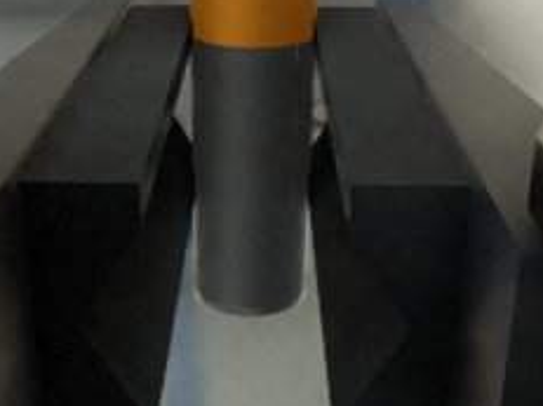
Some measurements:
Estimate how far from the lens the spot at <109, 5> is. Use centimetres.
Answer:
The depth of the spot at <109, 5> is 10.5 cm.
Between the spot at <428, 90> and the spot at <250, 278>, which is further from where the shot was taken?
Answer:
Comparing the spot at <428, 90> and the spot at <250, 278>, the more distant object is the spot at <250, 278>.
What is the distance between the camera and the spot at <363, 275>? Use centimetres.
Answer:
By my estimate, the spot at <363, 275> is 7.7 cm from the camera.
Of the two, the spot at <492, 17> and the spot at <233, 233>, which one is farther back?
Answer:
As for the spot at <492, 17> and the spot at <233, 233>, the farther away is the spot at <492, 17>.
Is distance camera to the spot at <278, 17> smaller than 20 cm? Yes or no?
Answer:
Yes.
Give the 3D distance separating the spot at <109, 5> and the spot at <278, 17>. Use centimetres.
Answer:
distance from the spot at <109, 5> to the spot at <278, 17> is roughly 1.9 cm
